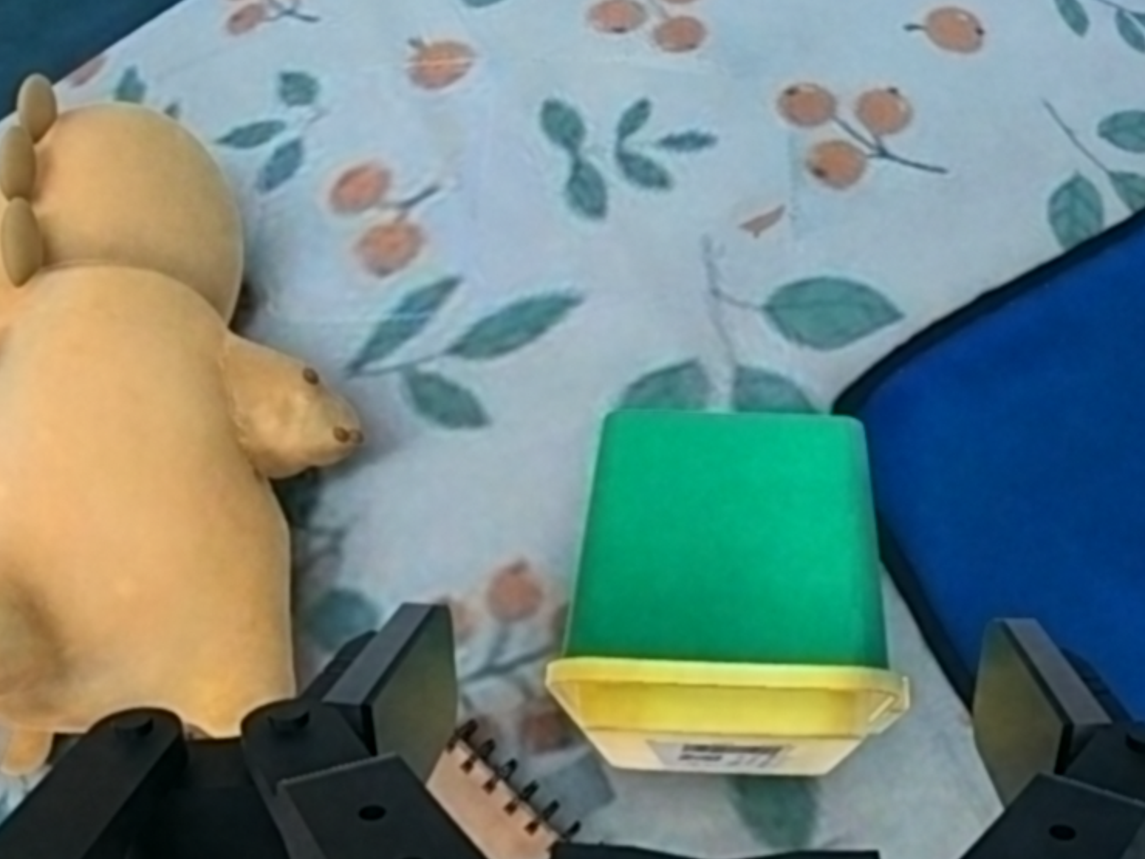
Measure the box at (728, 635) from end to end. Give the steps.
Physical size ≈ 8.7 cm
Opposite edges: (724, 772), (736, 413)
Size in the image = √((736 - 724)² + (772 - 413)²) = 359 px
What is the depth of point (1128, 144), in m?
0.322
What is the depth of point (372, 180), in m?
0.331
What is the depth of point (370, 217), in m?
0.326
